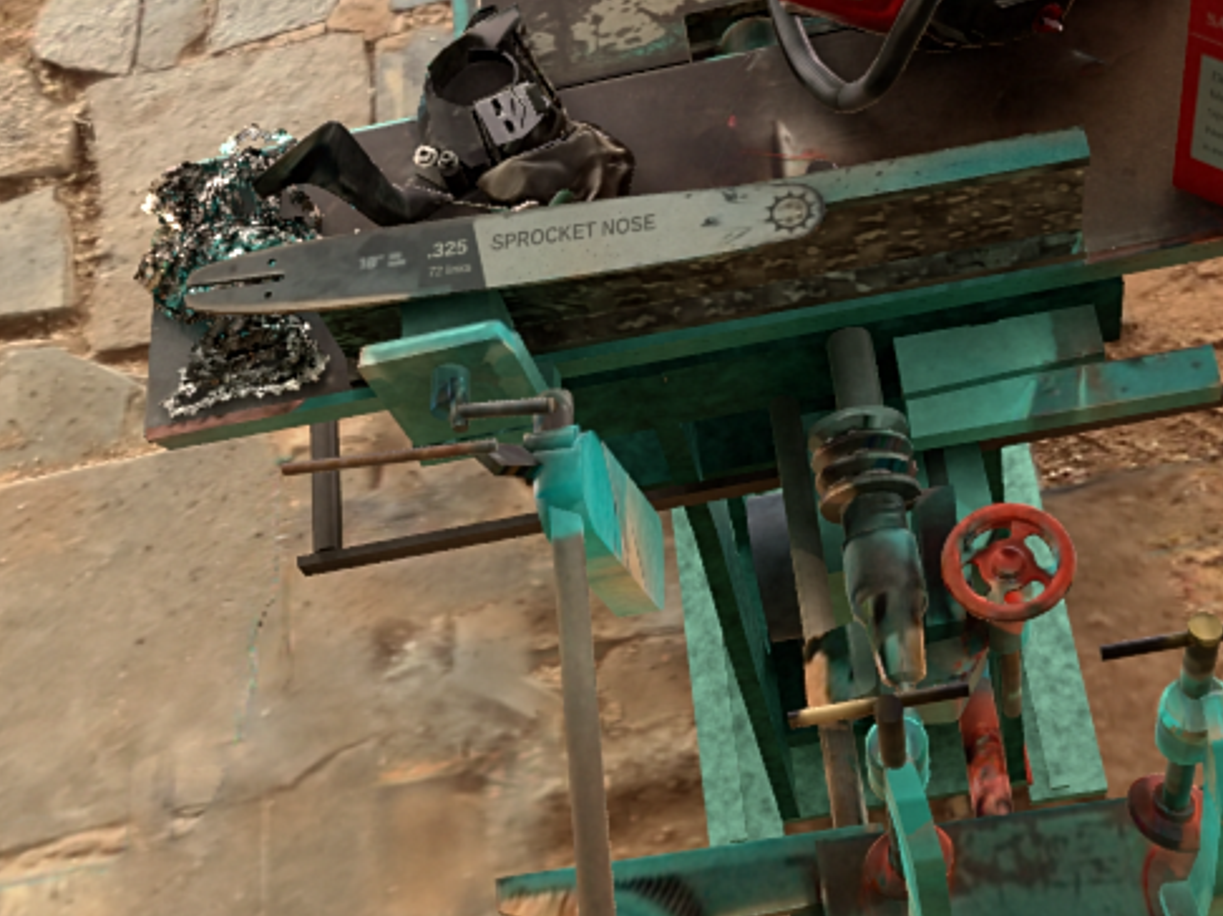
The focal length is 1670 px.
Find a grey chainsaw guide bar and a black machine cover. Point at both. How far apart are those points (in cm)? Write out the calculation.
Grey chainsaw guide bar: pixel (544, 245), depth ≈ 134.4 cm
Black machine cover: pixel (486, 64), depth ≈ 161.3 cm
Gap in the image plane ≈ 25.5 cm
Depth gap = 161.3 - 134.4 = 26.9 cm
Total distance = sqrt(gap in the image plane^2 + depth gap^2) = sqrt(25.5^2 + 26.9^2) = 37.1 cm
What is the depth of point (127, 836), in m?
2.351
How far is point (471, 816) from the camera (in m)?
2.290
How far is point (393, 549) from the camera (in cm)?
167.6
